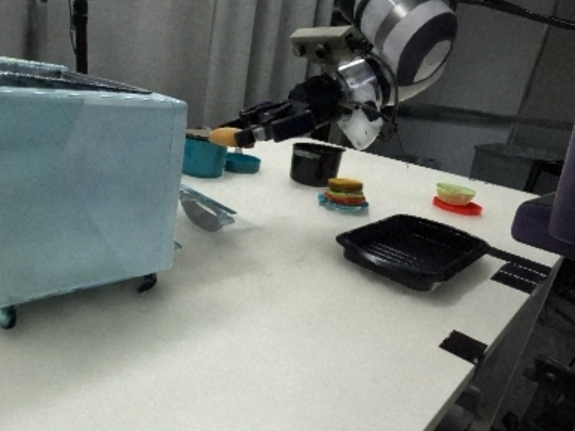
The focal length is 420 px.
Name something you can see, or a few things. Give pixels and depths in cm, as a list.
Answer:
- black baking pan (421,253): 68.7 cm
- black pot (305,168): 95.5 cm
- light blue toaster oven (66,213): 33.2 cm

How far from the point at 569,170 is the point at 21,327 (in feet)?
1.30

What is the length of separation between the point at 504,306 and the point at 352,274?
0.604 ft

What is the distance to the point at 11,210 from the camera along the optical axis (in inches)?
11.79

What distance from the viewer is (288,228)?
27.54 inches

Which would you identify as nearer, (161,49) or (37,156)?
(37,156)

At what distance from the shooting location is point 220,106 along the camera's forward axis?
1.60 m

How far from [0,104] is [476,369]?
475 mm

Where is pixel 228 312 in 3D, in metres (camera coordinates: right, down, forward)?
(-0.063, 0.100, 0.433)

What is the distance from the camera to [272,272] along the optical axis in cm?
53.8

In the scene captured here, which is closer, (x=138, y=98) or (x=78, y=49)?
(x=138, y=98)

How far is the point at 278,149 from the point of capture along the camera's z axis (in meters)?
1.37

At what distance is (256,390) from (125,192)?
203 millimetres

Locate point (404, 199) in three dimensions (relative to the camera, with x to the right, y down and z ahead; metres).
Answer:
(0.256, -0.036, 1.003)

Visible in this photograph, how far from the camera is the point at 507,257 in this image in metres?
0.75

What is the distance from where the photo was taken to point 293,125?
1.855 feet

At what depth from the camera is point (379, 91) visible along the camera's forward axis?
638 millimetres

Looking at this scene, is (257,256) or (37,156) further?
(257,256)
